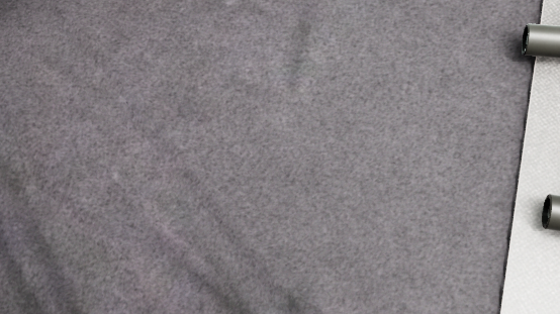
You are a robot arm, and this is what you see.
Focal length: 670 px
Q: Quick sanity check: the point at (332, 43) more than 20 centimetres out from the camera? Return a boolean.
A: true
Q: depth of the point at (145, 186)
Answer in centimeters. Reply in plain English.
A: The point at (145, 186) sits about 36.7 centimetres away.
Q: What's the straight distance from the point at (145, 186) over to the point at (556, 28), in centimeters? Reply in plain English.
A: Close to 23.6 centimetres.
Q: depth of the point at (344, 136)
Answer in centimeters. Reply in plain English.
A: It's roughly 36.8 centimetres from the lens.
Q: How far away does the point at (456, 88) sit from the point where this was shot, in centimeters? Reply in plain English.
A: Close to 37.5 centimetres.
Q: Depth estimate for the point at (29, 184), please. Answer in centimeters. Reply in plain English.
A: 37.5 centimetres or so.
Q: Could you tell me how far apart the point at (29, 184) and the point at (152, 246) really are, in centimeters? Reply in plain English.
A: Straight line: 8.3 centimetres.
